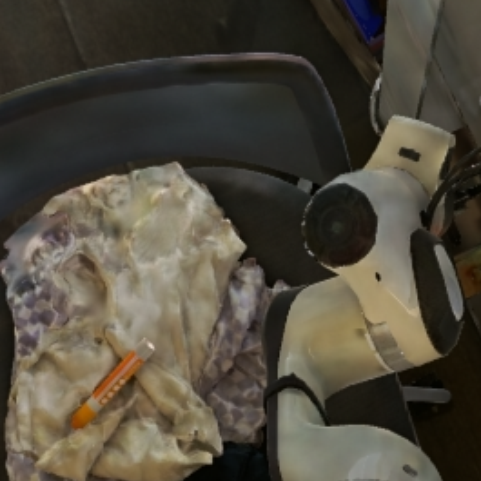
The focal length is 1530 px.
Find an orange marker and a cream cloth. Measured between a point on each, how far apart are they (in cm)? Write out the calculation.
Orange marker: at (117, 382), depth ≈ 170.3 cm
Cream cloth: at (184, 262), depth ≈ 176.4 cm
Gap across the image ≈ 14.7 cm
Depth gap = 176.4 - 170.3 = 6.1 cm
Total distance = sqrt(gap across the image^2 + depth gap^2) = sqrt(14.7^2 + 6.1^2) = 15.9 cm
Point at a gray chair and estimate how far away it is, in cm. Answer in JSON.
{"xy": [24, 147], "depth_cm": 149.1}
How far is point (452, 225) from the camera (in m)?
1.62
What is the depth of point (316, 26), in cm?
259.8
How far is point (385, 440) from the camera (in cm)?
114.6
